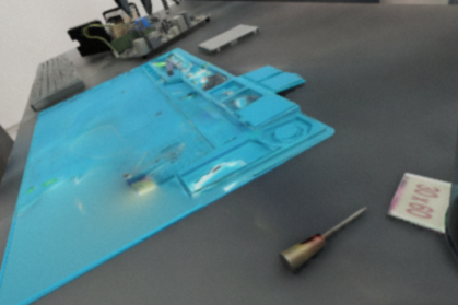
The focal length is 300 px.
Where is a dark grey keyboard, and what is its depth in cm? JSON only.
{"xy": [54, 74], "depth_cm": 74.2}
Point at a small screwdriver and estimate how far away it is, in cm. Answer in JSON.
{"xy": [290, 258], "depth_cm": 16.5}
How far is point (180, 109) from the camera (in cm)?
37.6
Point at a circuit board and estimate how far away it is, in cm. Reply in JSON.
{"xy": [125, 47], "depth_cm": 75.5}
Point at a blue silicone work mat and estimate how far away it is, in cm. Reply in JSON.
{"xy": [176, 135], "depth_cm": 33.7}
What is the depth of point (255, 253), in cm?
18.8
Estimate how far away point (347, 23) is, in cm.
44.2
